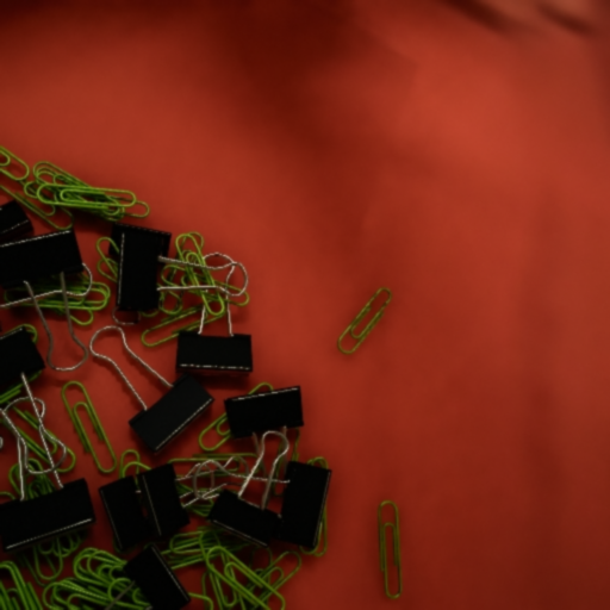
Work out whether the spot at pixel (414, 179) or the black binder clip at (166, 495) is the more distant one.
Answer:
The spot at pixel (414, 179).
depth from camera for the spot at pixel (17, 567)
Answer:
Approximately 0.184 meters.
Which one is closer to the lens, the spot at pixel (166, 282) or the spot at pixel (450, 18), in this image?
Answer:
The spot at pixel (166, 282).
Can you tell how far the spot at pixel (24, 359) is from the camera?
Answer:
Approximately 0.194 meters.
Say the depth of the spot at pixel (188, 2).
Answer:
Approximately 0.253 meters.
What's the z-distance of the spot at pixel (479, 153) from the camera?
Answer:
Approximately 0.273 meters.
Distance between the black binder clip at (166, 495) and the spot at pixel (479, 153) please
Answer:
Approximately 0.186 meters.
